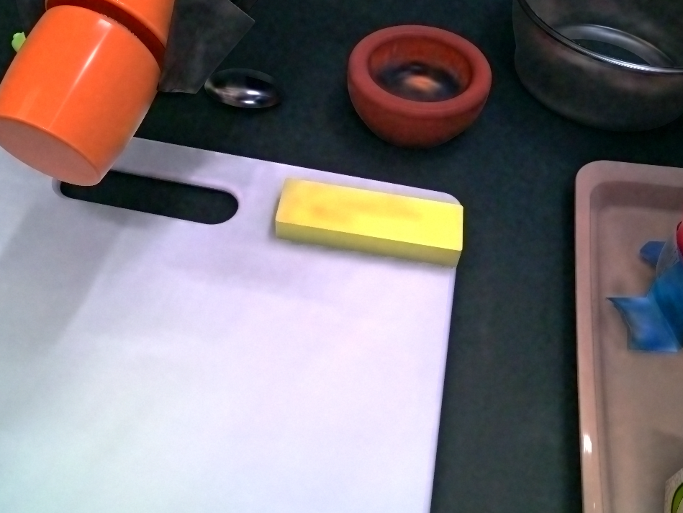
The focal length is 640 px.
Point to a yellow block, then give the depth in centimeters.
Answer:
[393,231], 26.0 centimeters

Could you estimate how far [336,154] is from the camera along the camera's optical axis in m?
0.311

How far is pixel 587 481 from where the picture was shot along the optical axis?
0.208 meters

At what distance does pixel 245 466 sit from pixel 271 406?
0.074 feet

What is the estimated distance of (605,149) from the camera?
0.323m

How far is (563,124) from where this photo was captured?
33.3 centimetres

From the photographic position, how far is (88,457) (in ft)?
0.692

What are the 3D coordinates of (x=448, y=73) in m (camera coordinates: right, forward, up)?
(0.054, 0.324, 0.092)

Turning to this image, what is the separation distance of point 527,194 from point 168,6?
0.607 ft

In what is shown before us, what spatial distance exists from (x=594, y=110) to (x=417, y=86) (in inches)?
3.46

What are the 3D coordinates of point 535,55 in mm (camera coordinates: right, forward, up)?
(95, 315, 99)

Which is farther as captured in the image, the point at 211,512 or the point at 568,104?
the point at 568,104

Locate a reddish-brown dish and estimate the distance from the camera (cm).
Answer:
(440, 85), 32.5 cm

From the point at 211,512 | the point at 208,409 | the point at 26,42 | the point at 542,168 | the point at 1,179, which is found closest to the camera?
the point at 26,42

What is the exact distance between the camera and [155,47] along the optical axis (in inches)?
7.37

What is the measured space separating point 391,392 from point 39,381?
12.4cm

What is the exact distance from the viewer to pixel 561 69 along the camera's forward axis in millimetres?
306

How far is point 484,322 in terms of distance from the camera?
25.8 centimetres

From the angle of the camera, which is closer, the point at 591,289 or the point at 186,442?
the point at 186,442
